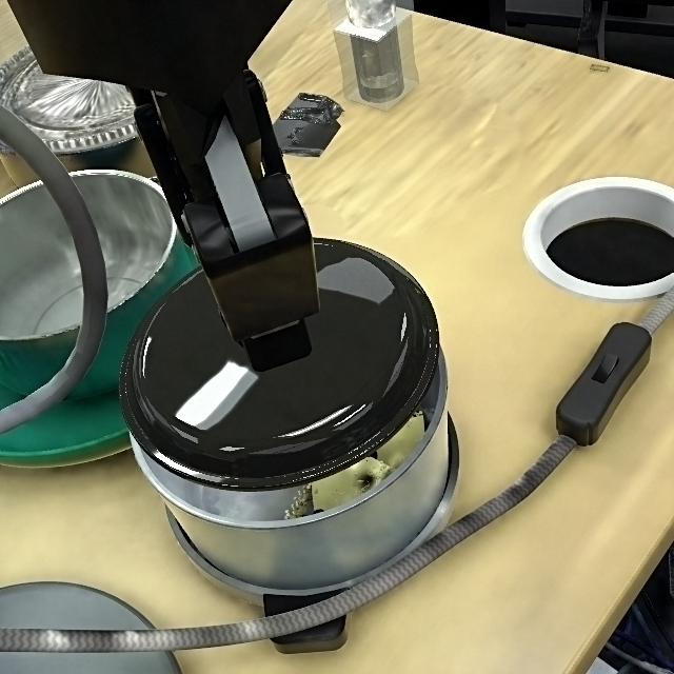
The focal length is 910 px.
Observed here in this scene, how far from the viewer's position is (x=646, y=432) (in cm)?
38.1

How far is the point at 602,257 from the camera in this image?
1555mm

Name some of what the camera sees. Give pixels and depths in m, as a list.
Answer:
- clear container (368, 42): 0.538 m
- black lamp cord switch (582, 420): 0.369 m

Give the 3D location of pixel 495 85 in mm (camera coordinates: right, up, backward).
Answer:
(100, 158, -570)

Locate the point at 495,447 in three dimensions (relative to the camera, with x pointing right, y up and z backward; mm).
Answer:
(68, -47, -388)

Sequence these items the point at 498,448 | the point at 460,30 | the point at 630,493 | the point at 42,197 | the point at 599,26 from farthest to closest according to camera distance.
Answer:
the point at 599,26 → the point at 460,30 → the point at 42,197 → the point at 498,448 → the point at 630,493

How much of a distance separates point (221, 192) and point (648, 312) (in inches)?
10.62

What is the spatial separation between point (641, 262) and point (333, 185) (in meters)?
1.130

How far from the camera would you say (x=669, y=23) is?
71.81 inches

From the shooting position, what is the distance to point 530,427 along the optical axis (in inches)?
15.44

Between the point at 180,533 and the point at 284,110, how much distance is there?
31.8cm

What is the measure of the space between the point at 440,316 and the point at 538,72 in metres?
0.216

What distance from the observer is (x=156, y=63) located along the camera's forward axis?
0.209 metres

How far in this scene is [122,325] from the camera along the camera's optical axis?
0.411 metres

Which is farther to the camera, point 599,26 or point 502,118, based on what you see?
point 599,26

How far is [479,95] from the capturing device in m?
0.565

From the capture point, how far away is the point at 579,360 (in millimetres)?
412
